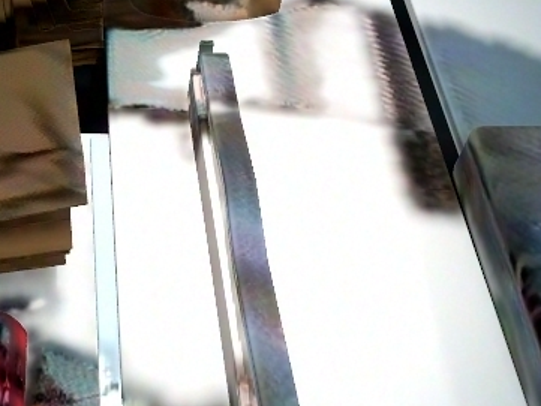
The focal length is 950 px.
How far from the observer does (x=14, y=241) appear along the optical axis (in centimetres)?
138.5

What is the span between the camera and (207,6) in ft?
6.240

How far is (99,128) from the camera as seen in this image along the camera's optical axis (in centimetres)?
216.4

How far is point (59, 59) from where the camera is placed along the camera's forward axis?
4.949ft

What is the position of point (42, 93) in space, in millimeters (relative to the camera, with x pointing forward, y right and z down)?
(1486, -361, -173)

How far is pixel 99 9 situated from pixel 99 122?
31.5cm

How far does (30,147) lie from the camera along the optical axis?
1432 millimetres

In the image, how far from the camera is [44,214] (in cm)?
140.3

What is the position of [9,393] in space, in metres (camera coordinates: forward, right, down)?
(1.386, -0.380, 0.276)

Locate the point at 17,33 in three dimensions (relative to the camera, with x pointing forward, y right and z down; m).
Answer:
(1.909, -0.517, -0.345)

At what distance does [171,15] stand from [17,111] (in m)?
0.528

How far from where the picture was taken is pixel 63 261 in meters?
1.456

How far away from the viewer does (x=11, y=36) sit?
193.6 centimetres

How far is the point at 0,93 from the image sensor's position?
1.485m
